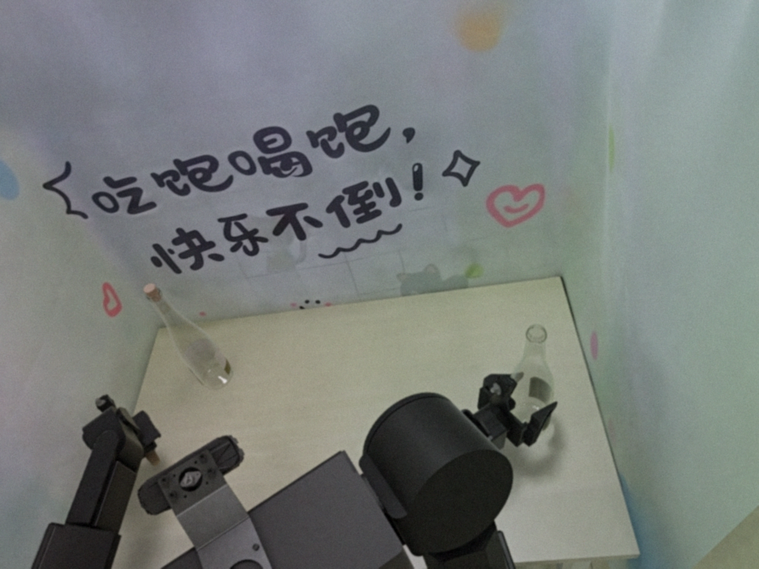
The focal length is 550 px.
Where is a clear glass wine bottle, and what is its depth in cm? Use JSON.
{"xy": [214, 368], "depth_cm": 120.2}
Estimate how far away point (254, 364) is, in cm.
128.5
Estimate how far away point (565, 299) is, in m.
1.246
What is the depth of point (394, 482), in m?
0.524
